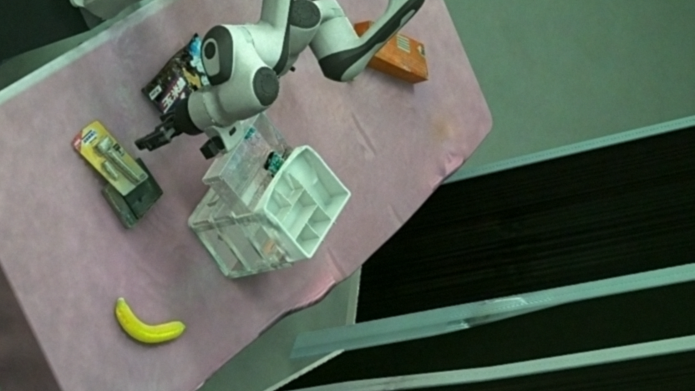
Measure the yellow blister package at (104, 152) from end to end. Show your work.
Physical size ≈ 15.9 cm
Endpoints: (82, 130), (137, 185)
Size in pixels = √((137 - 82)² + (185 - 130)²) = 78 px
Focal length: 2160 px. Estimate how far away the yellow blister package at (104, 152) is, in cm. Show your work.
Depth = focal length · physical size / size in pixels = 2160 · 15.9 / 78 = 440.3 cm
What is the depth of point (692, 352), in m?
4.47
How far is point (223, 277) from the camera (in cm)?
461.1
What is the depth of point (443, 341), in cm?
535.7
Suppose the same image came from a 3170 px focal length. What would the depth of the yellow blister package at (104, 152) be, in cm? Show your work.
Depth = focal length · physical size / size in pixels = 3170 · 15.9 / 78 = 646.2 cm
